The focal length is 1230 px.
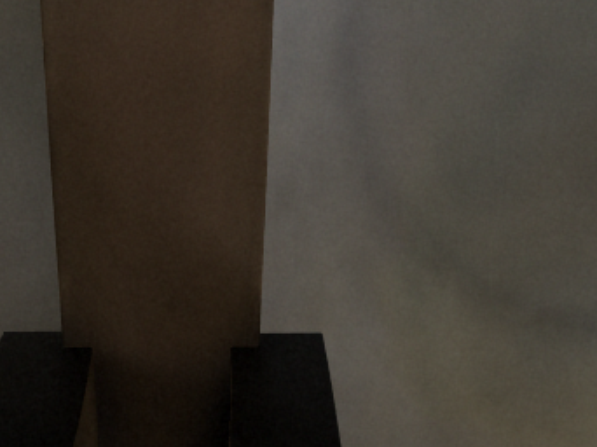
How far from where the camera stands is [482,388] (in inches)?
6.78

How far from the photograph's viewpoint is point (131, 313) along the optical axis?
0.278ft

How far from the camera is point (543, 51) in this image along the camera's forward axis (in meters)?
0.17

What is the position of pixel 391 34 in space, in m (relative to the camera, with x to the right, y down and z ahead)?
(0.012, -0.025, 0.164)

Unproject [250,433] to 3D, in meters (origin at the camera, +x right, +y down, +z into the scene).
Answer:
(-0.003, 0.013, 0.074)

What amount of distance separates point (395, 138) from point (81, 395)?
0.321ft

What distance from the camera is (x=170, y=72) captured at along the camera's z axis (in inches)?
3.10

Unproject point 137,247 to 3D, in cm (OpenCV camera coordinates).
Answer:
(-1.1, 0.2, 8.3)

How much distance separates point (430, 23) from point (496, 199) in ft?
0.09

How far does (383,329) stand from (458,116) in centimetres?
3.1

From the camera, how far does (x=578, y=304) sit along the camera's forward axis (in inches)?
7.06

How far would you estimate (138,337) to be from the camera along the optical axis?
0.280 ft

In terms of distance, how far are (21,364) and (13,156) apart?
91 millimetres

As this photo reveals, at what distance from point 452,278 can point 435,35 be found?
0.113 feet

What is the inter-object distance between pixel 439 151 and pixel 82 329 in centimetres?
9.4

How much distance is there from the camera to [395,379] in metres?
0.17

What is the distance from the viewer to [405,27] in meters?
0.16

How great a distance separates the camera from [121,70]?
3.09 inches
